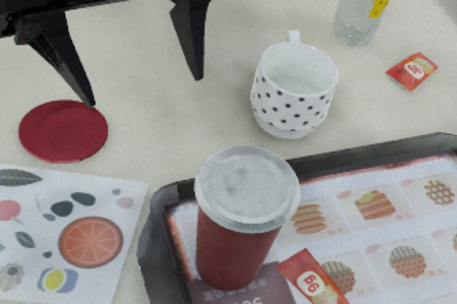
the white polka dot mug measured width ... 8.9 cm
farthest of the colourful printed sheet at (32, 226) and the white polka dot mug ... The white polka dot mug
width of the red coaster ... 8.8 cm
the red coaster observed depth ... 71.4 cm
